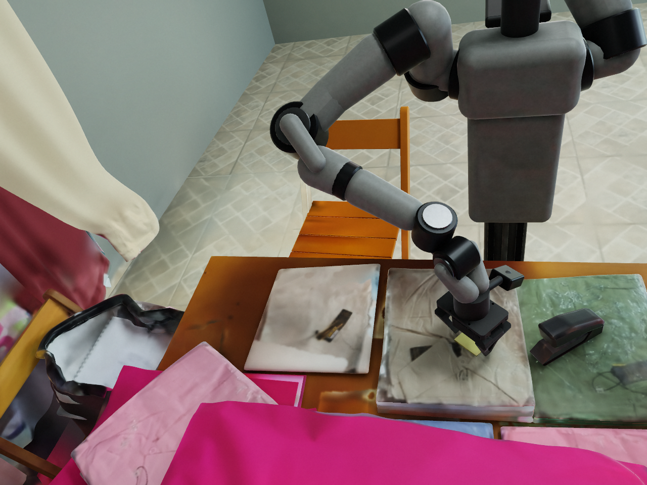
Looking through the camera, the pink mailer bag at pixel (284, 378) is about 101 cm away.
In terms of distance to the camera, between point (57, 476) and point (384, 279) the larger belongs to point (384, 279).
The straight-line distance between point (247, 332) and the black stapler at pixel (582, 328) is 65 cm.
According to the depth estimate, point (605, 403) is 83 cm from the camera.
